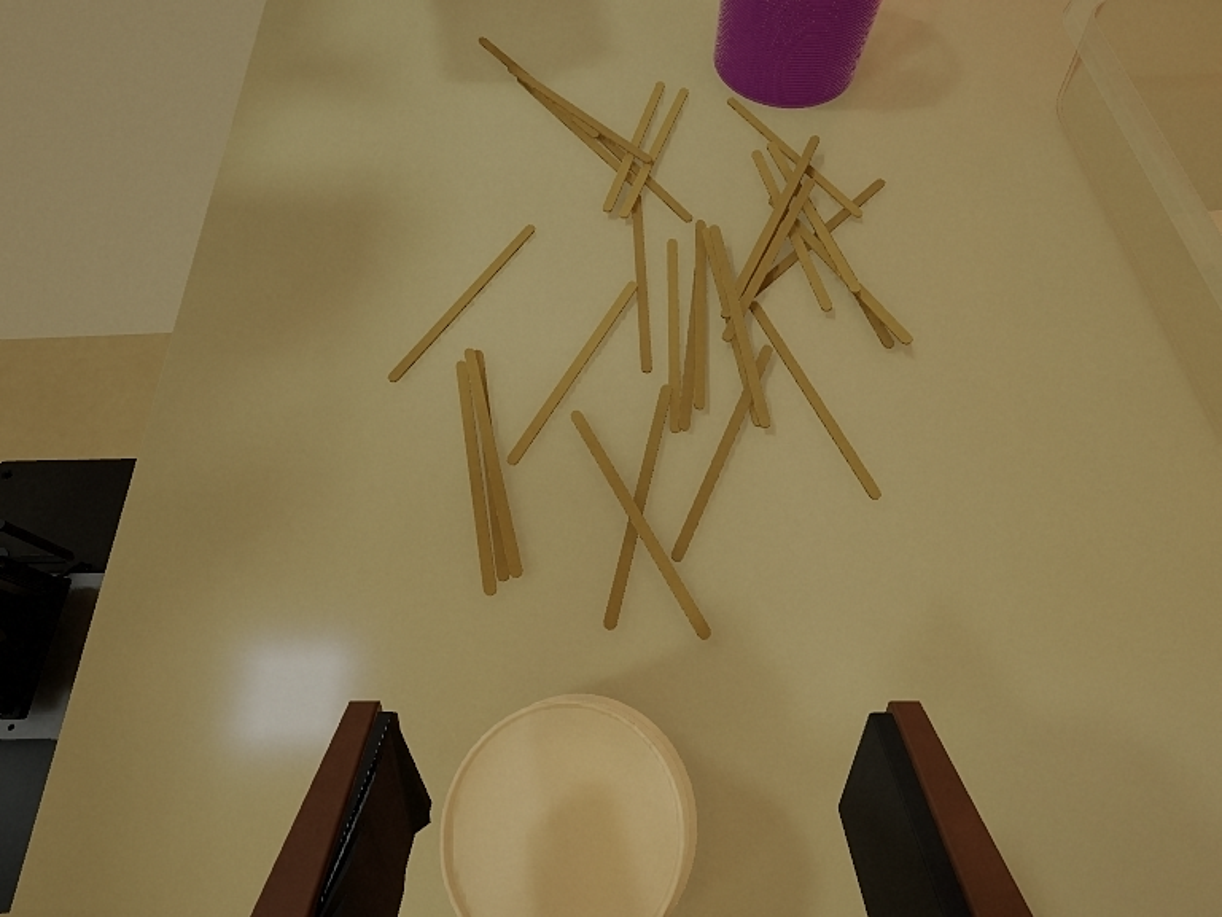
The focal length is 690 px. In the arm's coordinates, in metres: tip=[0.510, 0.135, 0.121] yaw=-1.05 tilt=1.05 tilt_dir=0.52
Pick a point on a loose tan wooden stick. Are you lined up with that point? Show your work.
Loose tan wooden stick: pixel (759, 311)
Spot straight below the gripper: (625, 773)
Offset right in the image ≈ 0.066 m
Offset up in the image ≈ 0.198 m
Image right, in the arm's axes = (cos(yaw), sin(yaw)) = (cos(-1.05), sin(-1.05)) = (0.498, -0.867)
Image up, in the arm's axes = (-sin(yaw), cos(yaw)) = (0.867, 0.498)
Move = offset right × image right + offset up × image up = 0.066 × (0.498, -0.867) + 0.198 × (0.867, 0.498) = (0.205, 0.041) m
Target = tip + move = (0.510, 0.135) + (0.205, 0.041) = (0.715, 0.176) m
Distance to move = √(0.205² + 0.041²) = 0.209 m
Lined up (within 0.02 m)? 0.209 ≥ 0.02, so no
